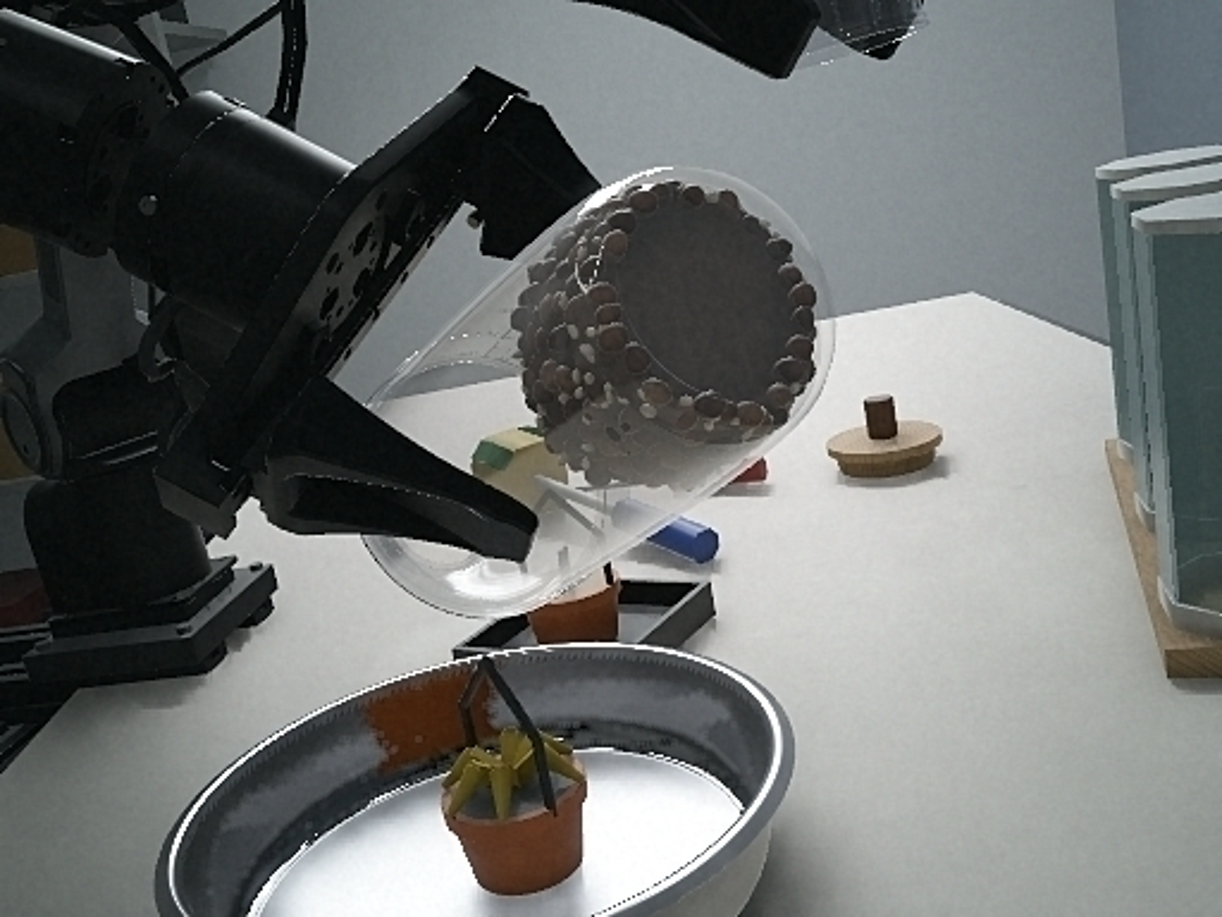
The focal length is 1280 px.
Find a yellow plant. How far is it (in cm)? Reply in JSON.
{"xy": [509, 801], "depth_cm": 46.6}
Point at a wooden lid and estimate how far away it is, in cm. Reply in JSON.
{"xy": [908, 447], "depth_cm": 88.5}
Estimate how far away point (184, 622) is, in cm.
77.8
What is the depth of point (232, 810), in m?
0.520
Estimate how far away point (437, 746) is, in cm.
59.4
